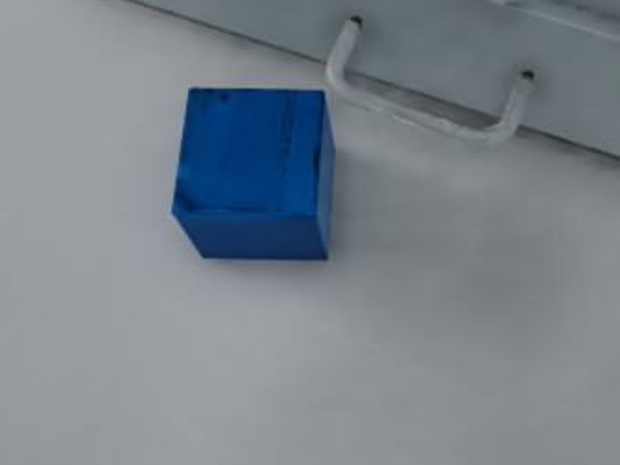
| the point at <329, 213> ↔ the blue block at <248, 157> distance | 4.7 centimetres |
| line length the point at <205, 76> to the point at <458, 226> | 12.3 centimetres |
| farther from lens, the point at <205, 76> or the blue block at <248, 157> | The point at <205, 76> |
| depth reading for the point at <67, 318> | 34.7 centimetres |
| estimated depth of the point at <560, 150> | 34.8 centimetres |
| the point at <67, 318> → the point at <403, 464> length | 13.4 centimetres |
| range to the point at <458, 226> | 34.2 centimetres |
